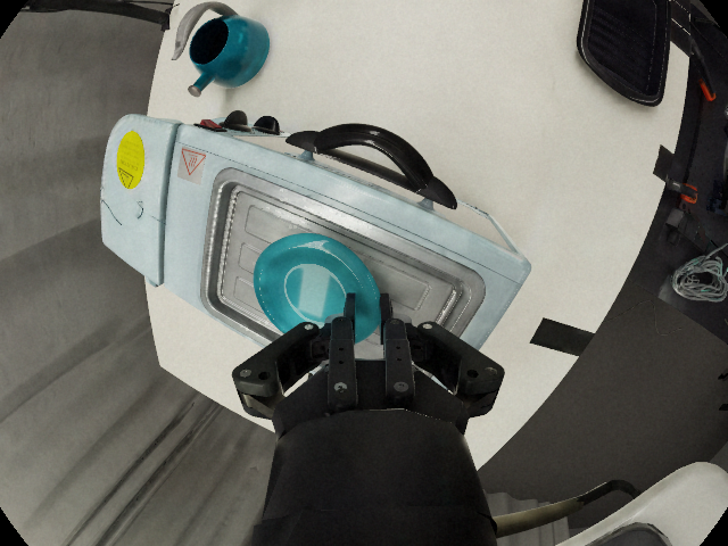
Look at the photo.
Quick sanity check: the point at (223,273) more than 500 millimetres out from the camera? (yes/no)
No.

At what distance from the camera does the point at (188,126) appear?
208 millimetres.

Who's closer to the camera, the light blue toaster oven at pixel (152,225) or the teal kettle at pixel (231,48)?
The light blue toaster oven.

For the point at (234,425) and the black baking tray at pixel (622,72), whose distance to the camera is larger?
The point at (234,425).

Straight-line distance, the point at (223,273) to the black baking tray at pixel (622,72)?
564 millimetres.

